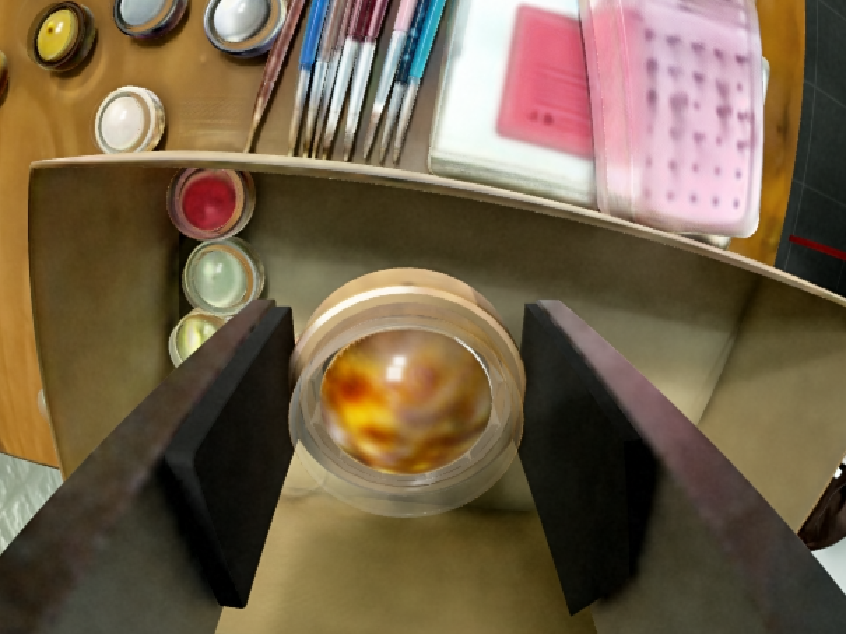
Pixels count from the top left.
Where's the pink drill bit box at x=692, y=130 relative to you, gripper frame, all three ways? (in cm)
Right: 10.0 centimeters; up: 5.2 centimeters; forward: 7.7 centimeters.
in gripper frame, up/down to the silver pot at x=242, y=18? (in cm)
Up: 10.1 centimeters.
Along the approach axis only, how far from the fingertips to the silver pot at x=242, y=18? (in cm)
13.0 centimeters.
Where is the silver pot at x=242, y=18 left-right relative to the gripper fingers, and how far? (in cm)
Left: 7.0 centimeters.
